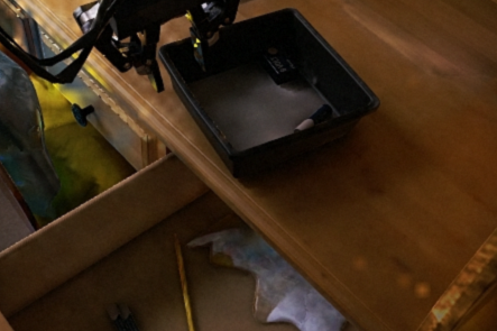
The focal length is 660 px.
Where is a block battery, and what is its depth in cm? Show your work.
Pixel: (278, 60)
Edges: (265, 48), (291, 81)
Size in the image = sqrt((291 - 265)^2 + (81 - 48)^2) = 42 px
True size ≈ 4.9 cm
Depth = focal length * true size / size in the image = 660 * 4.9 / 42 = 77.0 cm
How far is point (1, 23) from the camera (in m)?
0.936
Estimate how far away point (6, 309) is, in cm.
70.9
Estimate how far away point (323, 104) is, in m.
0.695
